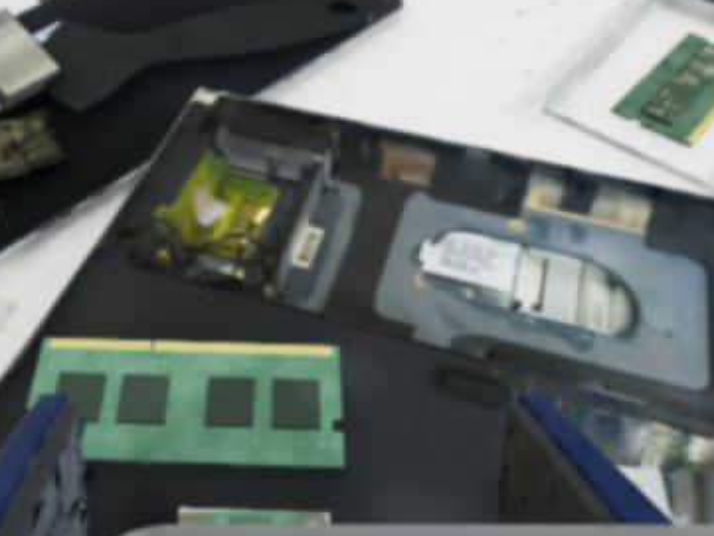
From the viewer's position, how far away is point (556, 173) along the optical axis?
0.742ft

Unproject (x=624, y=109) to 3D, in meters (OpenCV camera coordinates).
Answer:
(0.092, -0.056, 0.296)

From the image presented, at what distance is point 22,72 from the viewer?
10.21 inches

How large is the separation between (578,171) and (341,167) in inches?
2.57

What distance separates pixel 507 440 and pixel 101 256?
0.112m

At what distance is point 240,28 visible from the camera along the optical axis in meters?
0.298

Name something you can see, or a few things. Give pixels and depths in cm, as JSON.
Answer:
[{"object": "green ram module", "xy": [161, 412], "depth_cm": 15.7}, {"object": "black plastic scraper", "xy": [103, 80], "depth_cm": 27.1}]

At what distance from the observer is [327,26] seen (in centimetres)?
30.3

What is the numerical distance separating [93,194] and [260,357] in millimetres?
103

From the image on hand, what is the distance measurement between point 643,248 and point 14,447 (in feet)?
0.589

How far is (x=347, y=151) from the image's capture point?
9.29 inches

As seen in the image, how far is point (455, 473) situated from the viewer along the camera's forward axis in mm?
159

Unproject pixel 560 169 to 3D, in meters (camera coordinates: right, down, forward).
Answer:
(0.054, -0.027, 0.225)

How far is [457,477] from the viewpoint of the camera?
158 millimetres

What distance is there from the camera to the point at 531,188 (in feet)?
0.757
